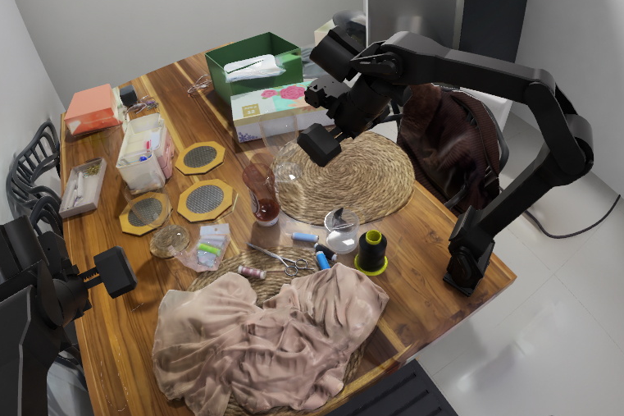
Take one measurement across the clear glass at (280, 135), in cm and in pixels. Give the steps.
Actual size ~ 17.6 cm
Endpoints: (275, 108), (290, 181)
Size in the image = sqrt((290 - 275)**2 + (181 - 108)**2) = 75 px
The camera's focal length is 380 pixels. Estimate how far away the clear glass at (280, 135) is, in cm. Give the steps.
Distance = focal length * actual size / size in the image = 380 * 17.6 / 75 = 89.2 cm
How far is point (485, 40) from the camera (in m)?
1.67
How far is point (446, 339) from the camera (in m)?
1.35
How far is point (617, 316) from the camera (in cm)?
124.1
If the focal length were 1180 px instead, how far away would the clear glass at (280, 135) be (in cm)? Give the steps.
Distance = focal length * actual size / size in the image = 1180 * 17.6 / 75 = 276.9 cm
